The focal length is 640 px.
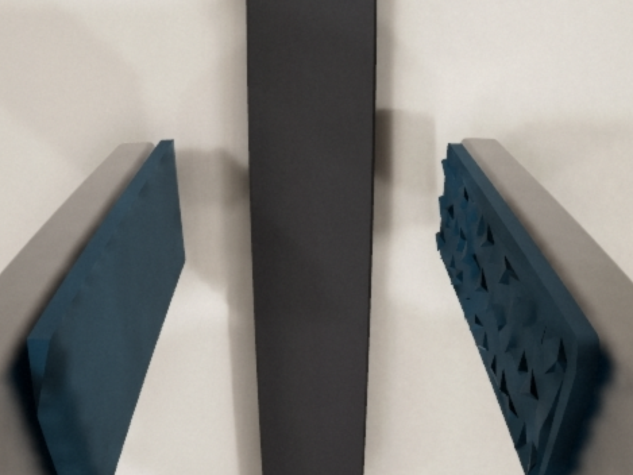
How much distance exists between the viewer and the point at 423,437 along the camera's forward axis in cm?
12.5

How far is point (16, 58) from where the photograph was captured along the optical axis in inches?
4.00

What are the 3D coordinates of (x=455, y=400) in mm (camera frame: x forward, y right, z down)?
(122, 28, 32)

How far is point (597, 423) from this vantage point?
0.05 metres

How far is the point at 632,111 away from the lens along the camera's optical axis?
4.14 inches

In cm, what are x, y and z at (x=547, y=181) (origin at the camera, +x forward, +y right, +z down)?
(10.9, 4.1, -1.0)

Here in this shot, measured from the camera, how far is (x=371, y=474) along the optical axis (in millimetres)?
127

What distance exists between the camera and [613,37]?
0.10m

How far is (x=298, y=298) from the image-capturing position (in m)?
0.10

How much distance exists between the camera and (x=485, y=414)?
12.3 centimetres

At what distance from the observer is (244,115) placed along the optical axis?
0.11 meters

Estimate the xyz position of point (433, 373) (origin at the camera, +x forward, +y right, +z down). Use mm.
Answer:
(120, 23, 26)
